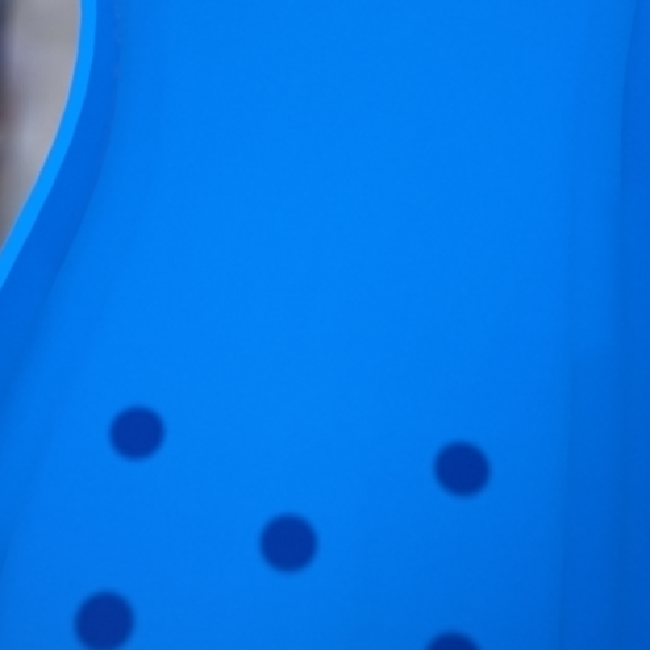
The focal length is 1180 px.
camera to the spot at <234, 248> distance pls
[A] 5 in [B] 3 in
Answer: A
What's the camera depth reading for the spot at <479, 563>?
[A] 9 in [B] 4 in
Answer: B
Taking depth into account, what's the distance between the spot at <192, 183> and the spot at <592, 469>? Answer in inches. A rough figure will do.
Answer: 2 in
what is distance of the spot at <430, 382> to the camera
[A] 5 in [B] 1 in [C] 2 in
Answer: A
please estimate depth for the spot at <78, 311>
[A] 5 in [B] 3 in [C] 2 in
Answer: A
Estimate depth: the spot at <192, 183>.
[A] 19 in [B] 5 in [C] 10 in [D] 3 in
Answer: B
